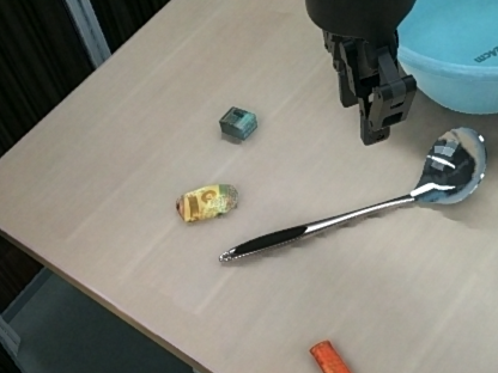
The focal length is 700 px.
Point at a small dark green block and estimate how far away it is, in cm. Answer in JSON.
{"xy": [238, 128], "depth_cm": 77.0}
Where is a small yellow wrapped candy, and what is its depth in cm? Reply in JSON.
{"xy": [216, 201], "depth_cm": 72.7}
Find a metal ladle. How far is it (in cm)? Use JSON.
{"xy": [447, 184], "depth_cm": 67.0}
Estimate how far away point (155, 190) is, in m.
0.774
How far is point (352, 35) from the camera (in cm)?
46.9
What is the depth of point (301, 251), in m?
0.677
